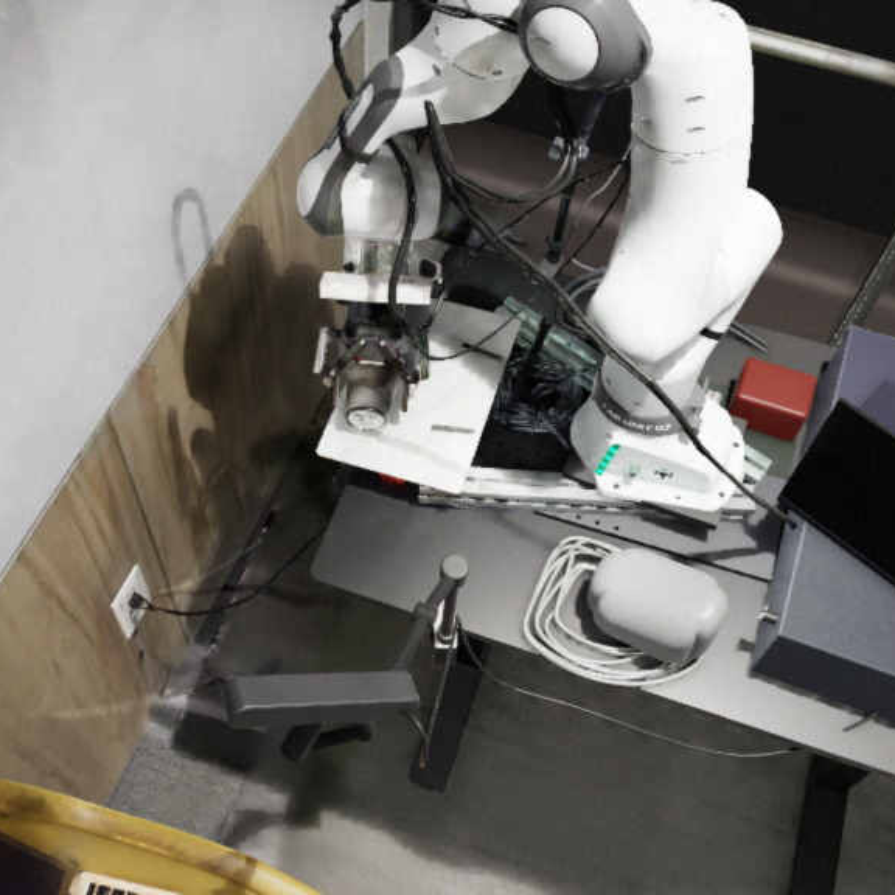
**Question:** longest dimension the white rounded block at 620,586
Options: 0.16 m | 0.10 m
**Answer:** 0.16 m

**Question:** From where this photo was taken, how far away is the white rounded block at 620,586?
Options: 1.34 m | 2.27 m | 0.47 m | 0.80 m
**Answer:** 1.34 m

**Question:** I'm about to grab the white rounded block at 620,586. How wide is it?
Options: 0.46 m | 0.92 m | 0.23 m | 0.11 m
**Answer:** 0.11 m

